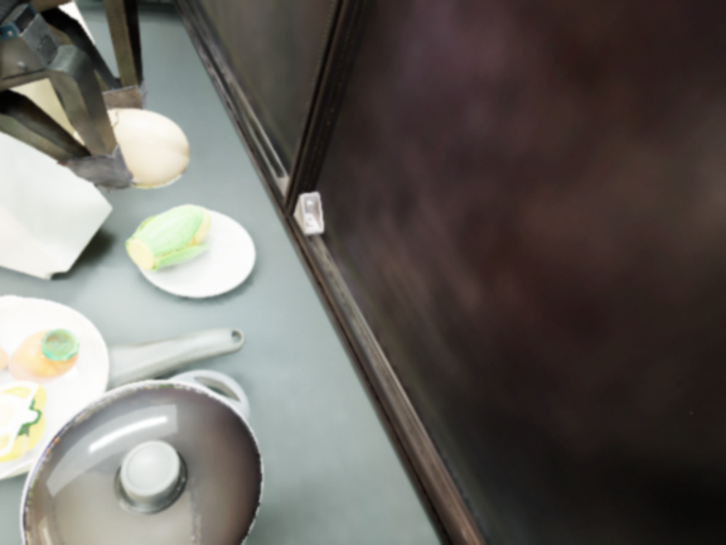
estimated depth of the cookware at pixel 203,379 (centimetres): 31.2
estimated depth of the pepper at pixel 1,430 (centimetres): 27.6
estimated depth of the toy corn at pixel 177,225 (centimetres): 38.2
